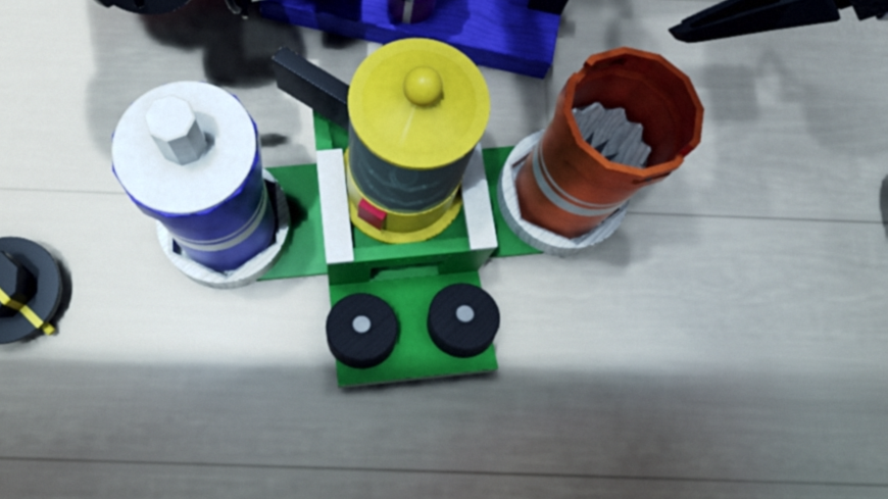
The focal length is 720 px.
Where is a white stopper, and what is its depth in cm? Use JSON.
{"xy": [183, 160], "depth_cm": 38.6}
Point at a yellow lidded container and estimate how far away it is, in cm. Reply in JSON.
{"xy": [391, 183], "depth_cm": 39.5}
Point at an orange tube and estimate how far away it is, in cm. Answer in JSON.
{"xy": [565, 181], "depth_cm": 45.6}
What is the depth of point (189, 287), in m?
0.537
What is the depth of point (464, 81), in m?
0.377
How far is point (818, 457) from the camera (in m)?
0.516
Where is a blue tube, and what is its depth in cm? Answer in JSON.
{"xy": [228, 250], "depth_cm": 48.0}
